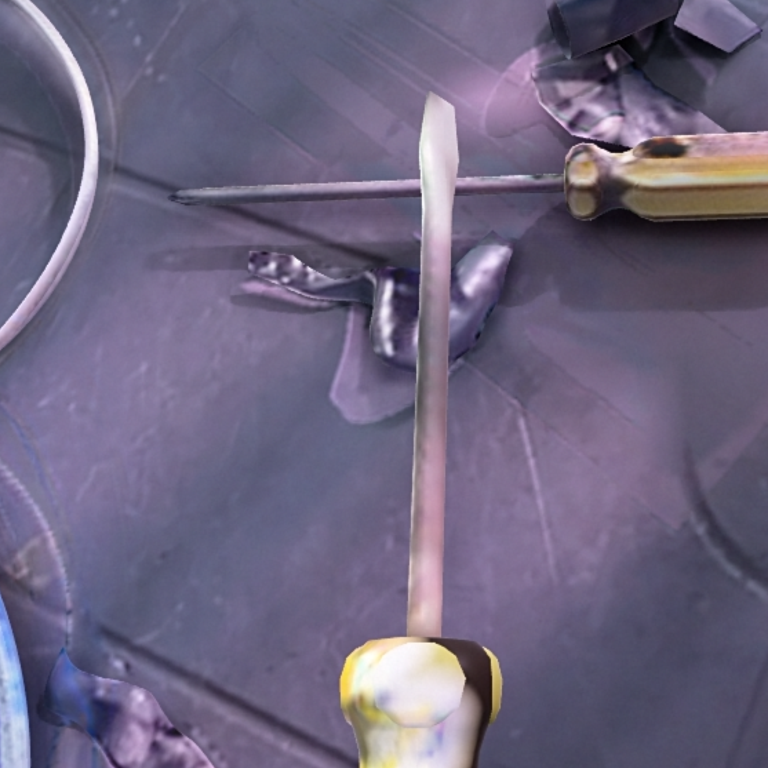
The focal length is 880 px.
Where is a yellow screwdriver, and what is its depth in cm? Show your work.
Location: (746, 168)
Edge pixels: (662, 136), (665, 220)
Size in the image = √((665 − 662)² + (220 − 136)²) = 84 px
Physical size ≈ 1.8 cm
Distance from the camera = focal length × physical size ÷ size in the image = 880 × 1.8 ÷ 84 = 18.9 cm
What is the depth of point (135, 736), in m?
0.181
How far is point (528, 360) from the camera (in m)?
0.199
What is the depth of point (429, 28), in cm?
23.3
